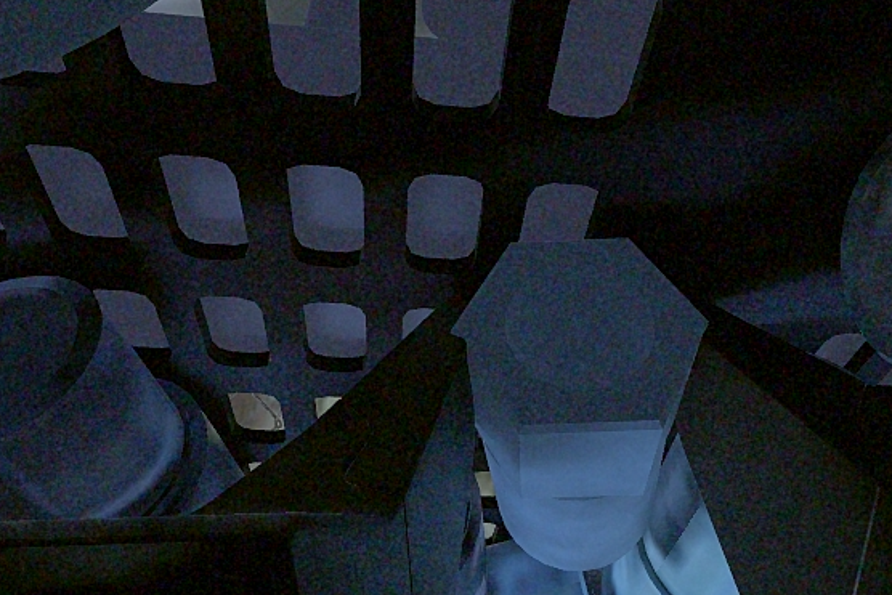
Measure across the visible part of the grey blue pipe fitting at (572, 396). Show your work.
Actual size: about 2.5 cm
Opposite edges: (468, 366), (671, 426)
Size in the image = sqrt((671 - 468)^2 + (426 - 366)^2) = 212 px
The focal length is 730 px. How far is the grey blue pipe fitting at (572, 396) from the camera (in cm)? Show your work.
Distance = focal length * actual size / size in the image = 730 * 2.5 / 212 = 8.6 cm
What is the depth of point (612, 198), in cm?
9.7
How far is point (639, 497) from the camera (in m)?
0.107
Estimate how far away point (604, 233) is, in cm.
10.2
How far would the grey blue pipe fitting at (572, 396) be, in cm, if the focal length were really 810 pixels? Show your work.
Distance = focal length * actual size / size in the image = 810 * 2.5 / 212 = 9.6 cm
